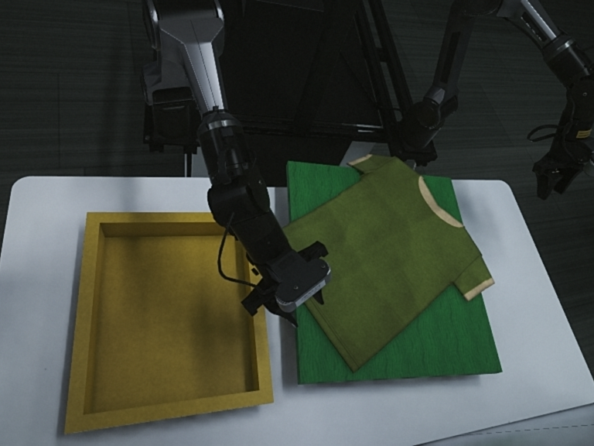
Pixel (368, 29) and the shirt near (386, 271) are 866 mm apart.
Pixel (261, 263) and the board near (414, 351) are 401 mm apart.
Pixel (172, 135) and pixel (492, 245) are 817 mm apart.
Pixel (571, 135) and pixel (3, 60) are 2135 mm apart.
